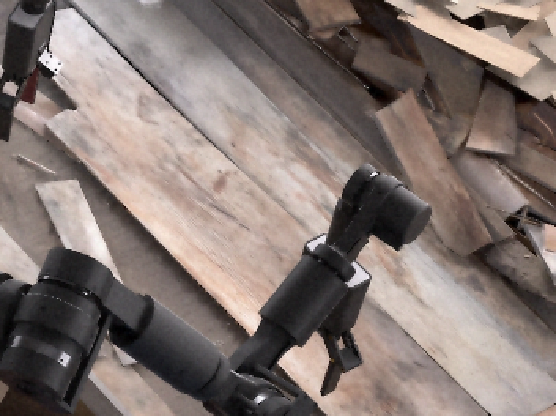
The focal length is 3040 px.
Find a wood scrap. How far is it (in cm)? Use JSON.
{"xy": [489, 126], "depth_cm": 453.8}
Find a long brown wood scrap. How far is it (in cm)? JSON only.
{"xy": [399, 123], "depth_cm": 454.6}
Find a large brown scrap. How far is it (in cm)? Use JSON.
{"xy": [329, 7], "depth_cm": 467.2}
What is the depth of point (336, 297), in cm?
383.7
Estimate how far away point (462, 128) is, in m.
4.553
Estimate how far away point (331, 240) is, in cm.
394.6
